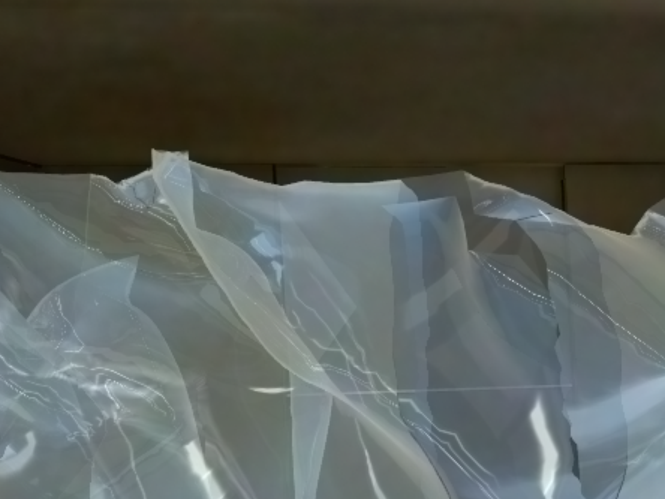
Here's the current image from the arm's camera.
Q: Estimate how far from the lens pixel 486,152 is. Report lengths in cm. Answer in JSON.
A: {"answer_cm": 36.5}
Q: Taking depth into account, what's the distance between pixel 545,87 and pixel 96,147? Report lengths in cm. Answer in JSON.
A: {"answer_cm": 19.0}
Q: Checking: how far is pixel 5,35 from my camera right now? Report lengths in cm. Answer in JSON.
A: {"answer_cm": 18.2}
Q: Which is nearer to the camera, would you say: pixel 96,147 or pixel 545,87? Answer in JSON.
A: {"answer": "pixel 545,87"}
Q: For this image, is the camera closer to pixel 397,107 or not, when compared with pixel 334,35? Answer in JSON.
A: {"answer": false}
